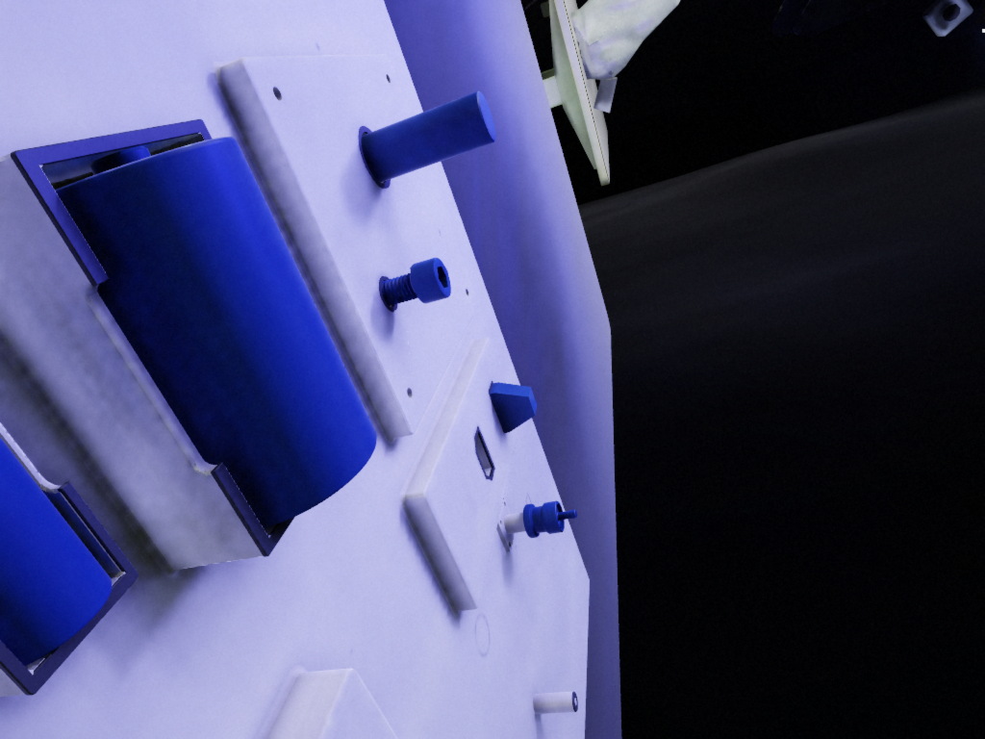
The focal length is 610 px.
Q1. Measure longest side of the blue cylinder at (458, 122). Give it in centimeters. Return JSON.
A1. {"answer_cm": 4.3}

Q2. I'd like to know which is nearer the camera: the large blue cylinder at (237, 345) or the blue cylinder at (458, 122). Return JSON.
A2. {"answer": "large blue cylinder"}

